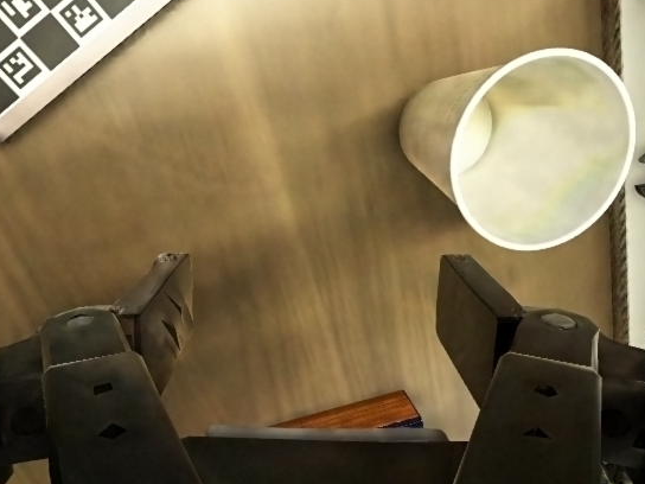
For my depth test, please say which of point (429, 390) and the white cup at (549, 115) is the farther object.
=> point (429, 390)
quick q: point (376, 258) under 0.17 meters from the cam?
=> No
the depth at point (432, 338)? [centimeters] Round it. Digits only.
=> 39
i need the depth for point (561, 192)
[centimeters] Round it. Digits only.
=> 28
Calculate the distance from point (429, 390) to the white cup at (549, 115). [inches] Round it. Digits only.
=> 9
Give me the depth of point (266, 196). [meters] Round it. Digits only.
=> 0.33
